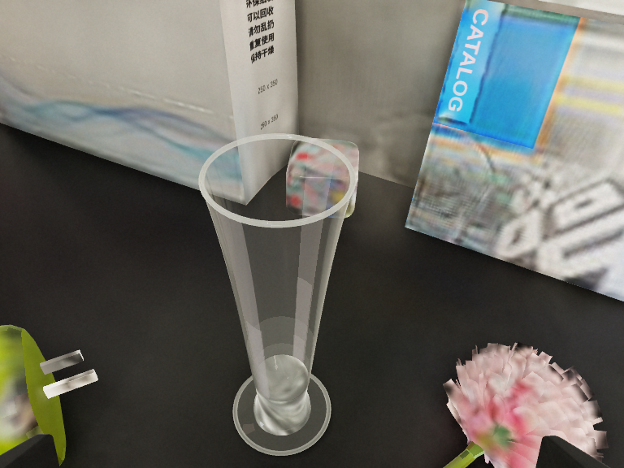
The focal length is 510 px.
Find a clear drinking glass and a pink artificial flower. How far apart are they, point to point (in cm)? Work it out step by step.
Clear drinking glass: at (260, 237), depth ≈ 14.4 cm
Pink artificial flower: at (504, 416), depth ≈ 21.2 cm
Offset in the image plane ≈ 12.0 cm
Depth offset = 21.2 - 14.4 = 6.8 cm
Straight-line distance = √(offset in the image plane² + depth offset²) = √(12.0² + 6.8²) = 13.8 cm
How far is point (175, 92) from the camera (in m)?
0.317
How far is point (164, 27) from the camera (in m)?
0.287
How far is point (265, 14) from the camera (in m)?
0.312
